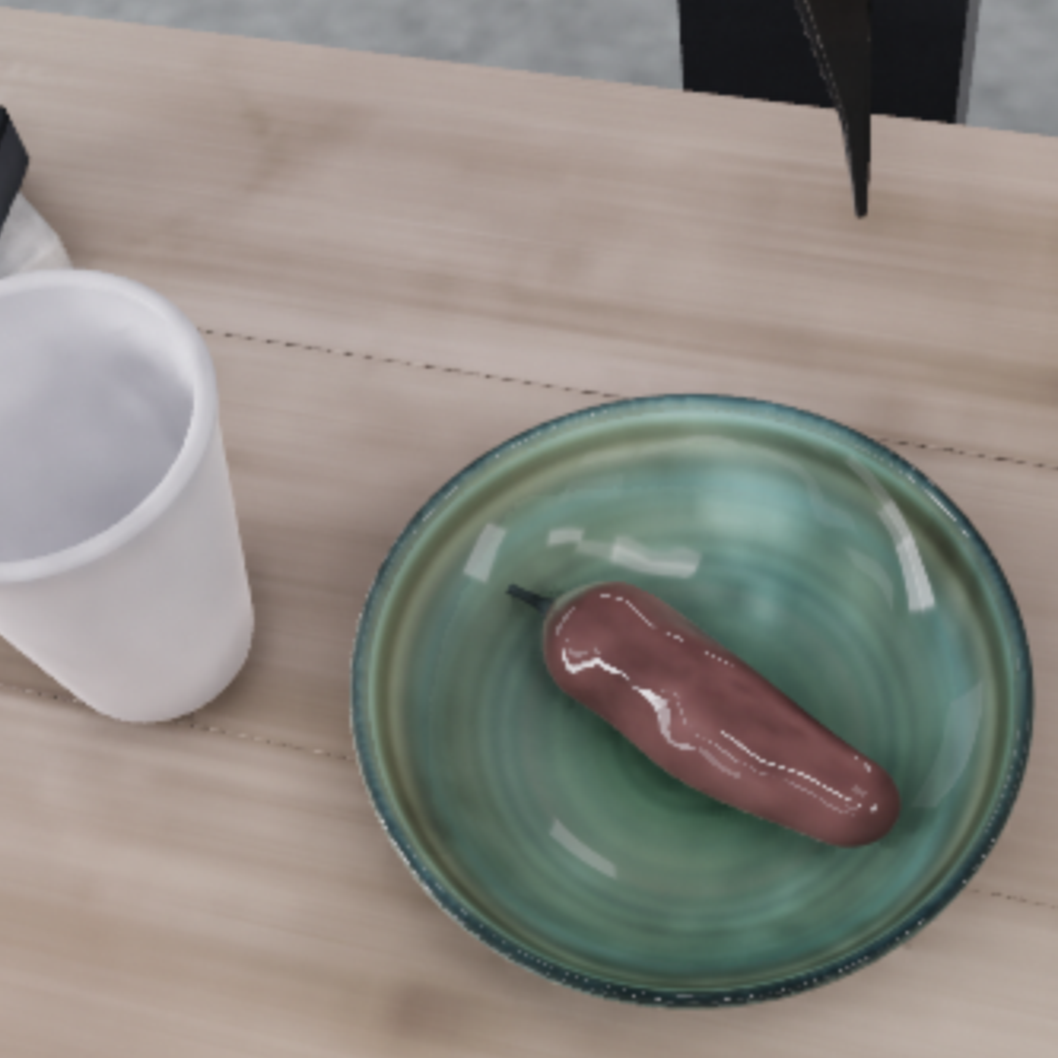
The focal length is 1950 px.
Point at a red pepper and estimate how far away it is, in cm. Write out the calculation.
Location: (776, 770)
Edges: (551, 597), (872, 845)
Size in pixels = √((872 - 551)² + (845 - 597)²) = 406 px
True size ≈ 12.3 cm
Depth = focal length × true size / size in pixels = 1950 × 12.3 / 406 = 59.1 cm
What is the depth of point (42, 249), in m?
0.71
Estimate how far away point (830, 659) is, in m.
0.61
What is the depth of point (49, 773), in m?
0.63
